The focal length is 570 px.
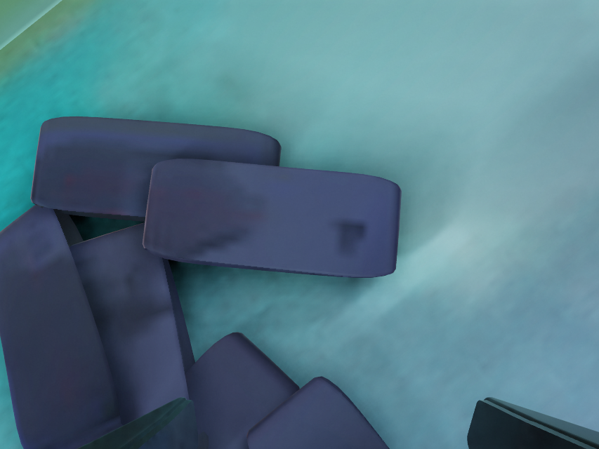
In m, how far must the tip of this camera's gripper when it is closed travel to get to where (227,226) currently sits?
0.06

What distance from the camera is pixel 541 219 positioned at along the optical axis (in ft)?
0.51

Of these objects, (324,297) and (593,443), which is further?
(324,297)

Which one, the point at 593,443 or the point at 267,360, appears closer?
the point at 593,443

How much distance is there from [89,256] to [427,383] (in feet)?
0.32

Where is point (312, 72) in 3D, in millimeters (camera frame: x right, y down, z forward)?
(4, -46, 171)

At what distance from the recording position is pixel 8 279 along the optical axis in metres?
0.15

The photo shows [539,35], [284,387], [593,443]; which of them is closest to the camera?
[593,443]

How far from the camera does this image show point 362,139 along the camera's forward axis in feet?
0.54

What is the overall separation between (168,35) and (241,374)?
0.11 metres

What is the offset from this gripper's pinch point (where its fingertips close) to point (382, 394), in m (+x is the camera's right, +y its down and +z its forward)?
(0.016, 0.011, 0.051)

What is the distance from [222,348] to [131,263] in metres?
0.03

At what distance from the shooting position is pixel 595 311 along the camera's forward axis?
15.0 cm

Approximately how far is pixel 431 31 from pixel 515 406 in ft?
0.39

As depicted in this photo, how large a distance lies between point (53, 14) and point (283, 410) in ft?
0.48

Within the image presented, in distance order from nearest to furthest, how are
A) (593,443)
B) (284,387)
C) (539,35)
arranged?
(593,443) → (284,387) → (539,35)

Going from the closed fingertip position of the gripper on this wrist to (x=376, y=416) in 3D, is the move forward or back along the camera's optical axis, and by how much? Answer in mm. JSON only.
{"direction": "forward", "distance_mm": 50}

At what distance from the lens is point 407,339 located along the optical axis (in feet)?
0.50

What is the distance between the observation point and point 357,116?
0.548 feet

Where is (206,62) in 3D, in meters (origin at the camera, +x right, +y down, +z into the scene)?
(-0.029, -0.050, 0.176)

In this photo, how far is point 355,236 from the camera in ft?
0.48

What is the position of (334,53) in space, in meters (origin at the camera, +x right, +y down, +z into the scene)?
(0.011, -0.052, 0.171)

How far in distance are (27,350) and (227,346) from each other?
0.05 m

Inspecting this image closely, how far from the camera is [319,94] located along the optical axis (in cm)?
17.0

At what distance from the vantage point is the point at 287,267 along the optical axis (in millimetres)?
147

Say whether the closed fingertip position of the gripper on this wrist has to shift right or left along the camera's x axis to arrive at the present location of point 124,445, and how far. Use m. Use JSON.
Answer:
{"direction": "left", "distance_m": 0.026}
